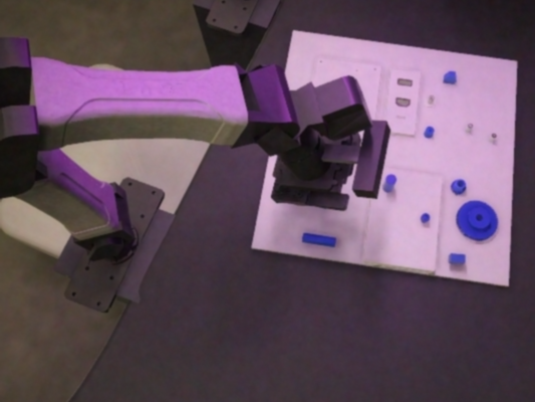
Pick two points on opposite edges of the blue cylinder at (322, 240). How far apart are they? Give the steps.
Real size ≈ 5.1 cm
Opposite edges: (302, 237), (336, 242)
Apparent size = sqrt((336 - 302)^2 + (242 - 237)^2) = 34 px
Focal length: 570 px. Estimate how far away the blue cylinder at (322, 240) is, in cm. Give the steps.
Depth = focal length * real size / apparent size = 570 * 5.1 / 34 = 85.5 cm
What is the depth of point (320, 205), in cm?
72.4
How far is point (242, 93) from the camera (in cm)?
54.5
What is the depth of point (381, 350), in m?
0.81
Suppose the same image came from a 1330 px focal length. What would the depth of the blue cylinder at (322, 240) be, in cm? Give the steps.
Depth = focal length * real size / apparent size = 1330 * 5.1 / 34 = 199.5 cm
